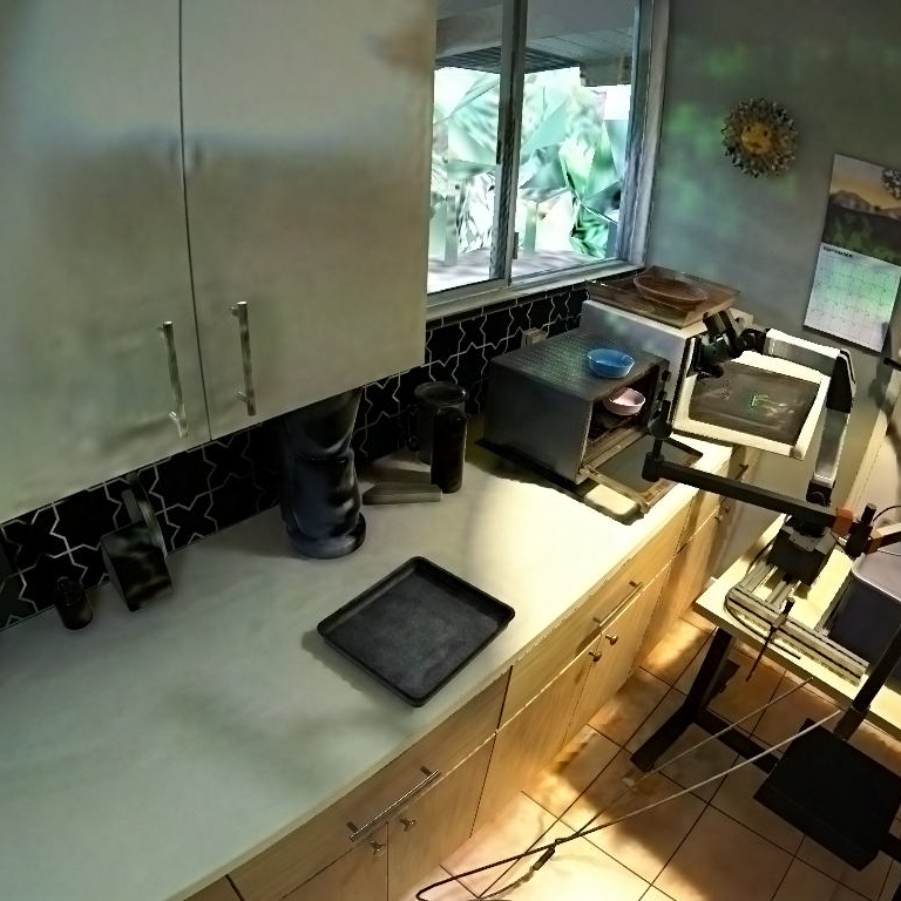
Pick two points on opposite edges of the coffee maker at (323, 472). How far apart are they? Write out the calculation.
Physical size ≈ 16.4 cm
Endpoints: (275, 474), (355, 472)
Size in the image = √((355 − 275)² + (474 − 472)²) = 80 px
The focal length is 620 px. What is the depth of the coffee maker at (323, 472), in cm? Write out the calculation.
Distance from the camera = focal length × physical size / size in the image = 620 × 16.4 / 80 = 127.1 cm
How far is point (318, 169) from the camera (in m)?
0.714
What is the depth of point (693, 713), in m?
1.751
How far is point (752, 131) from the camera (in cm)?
169.2
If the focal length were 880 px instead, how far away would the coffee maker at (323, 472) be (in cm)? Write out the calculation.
Distance from the camera = focal length × physical size / size in the image = 880 × 16.4 / 80 = 180.4 cm
